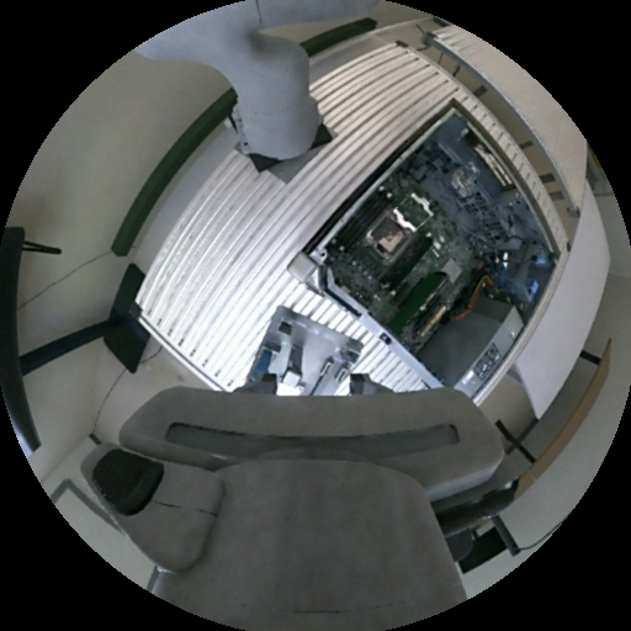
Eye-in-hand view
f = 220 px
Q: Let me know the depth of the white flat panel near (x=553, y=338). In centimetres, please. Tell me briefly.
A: The white flat panel near (x=553, y=338) sits about 51.7cm away.
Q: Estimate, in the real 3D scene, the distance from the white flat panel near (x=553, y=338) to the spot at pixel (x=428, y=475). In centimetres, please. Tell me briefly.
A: That's roughly 102.0cm.
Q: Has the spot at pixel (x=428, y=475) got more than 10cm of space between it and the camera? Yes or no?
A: No.
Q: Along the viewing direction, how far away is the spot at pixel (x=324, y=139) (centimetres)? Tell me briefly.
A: It's about 35.5cm away.
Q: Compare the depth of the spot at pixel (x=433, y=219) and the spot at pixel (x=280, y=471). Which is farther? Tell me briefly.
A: The more distant is the spot at pixel (x=433, y=219).
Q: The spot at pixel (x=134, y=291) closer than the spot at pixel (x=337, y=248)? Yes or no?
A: No.
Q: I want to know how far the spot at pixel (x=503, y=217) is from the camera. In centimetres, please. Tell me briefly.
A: Estimated at 32.4cm.
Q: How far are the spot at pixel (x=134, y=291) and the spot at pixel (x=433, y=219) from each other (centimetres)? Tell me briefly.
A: 172.9cm or so.
